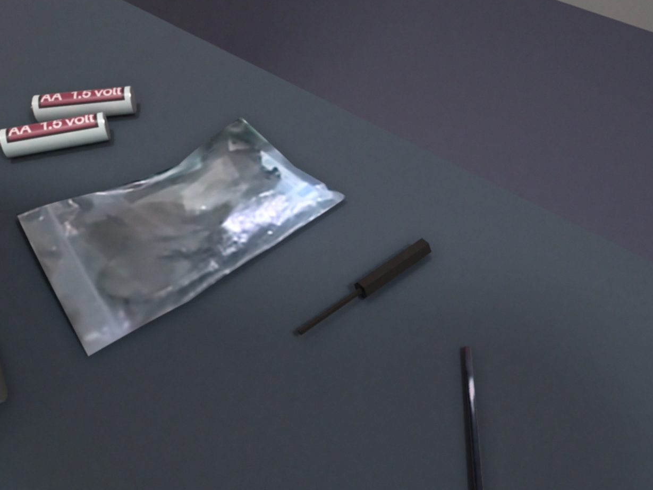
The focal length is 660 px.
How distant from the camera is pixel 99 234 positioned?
0.27 m

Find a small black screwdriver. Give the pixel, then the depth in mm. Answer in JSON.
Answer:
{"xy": [424, 247], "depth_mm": 266}

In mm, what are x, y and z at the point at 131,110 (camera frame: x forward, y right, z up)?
(336, -99, 68)

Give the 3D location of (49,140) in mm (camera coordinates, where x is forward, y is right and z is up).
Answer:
(315, -132, 50)

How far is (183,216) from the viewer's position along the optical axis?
27.7cm

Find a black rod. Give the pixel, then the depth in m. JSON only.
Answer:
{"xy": [479, 488], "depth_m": 0.204}

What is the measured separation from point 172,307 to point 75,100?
0.456ft

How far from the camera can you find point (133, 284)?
258 millimetres

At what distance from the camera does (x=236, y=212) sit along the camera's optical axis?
0.917 feet

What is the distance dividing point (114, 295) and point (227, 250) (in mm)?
47

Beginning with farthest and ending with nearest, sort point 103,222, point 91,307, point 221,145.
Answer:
point 221,145 → point 103,222 → point 91,307

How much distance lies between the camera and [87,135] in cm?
31.8

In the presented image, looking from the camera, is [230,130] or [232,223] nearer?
[232,223]

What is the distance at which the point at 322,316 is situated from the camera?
9.73 inches

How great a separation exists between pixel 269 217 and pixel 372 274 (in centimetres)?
5.4

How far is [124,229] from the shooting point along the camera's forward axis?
0.27 metres

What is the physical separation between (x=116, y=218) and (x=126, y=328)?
0.05 meters

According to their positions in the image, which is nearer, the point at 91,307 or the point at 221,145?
the point at 91,307

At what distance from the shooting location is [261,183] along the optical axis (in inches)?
11.49
